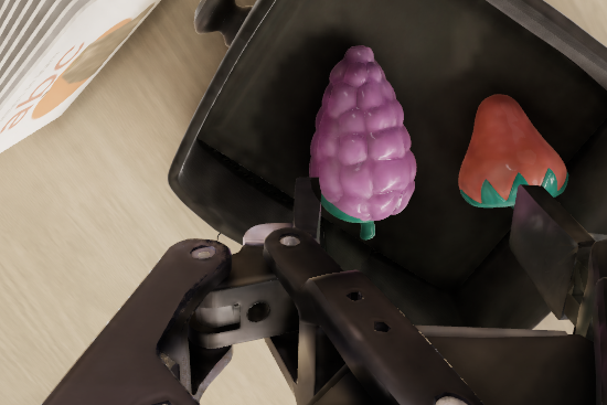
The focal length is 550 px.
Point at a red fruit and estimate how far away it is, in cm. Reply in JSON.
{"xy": [517, 148], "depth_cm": 22.9}
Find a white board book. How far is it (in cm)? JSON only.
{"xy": [21, 72], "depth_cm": 16.8}
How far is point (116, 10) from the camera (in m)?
0.196
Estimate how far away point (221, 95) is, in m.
0.257
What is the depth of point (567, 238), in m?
0.132
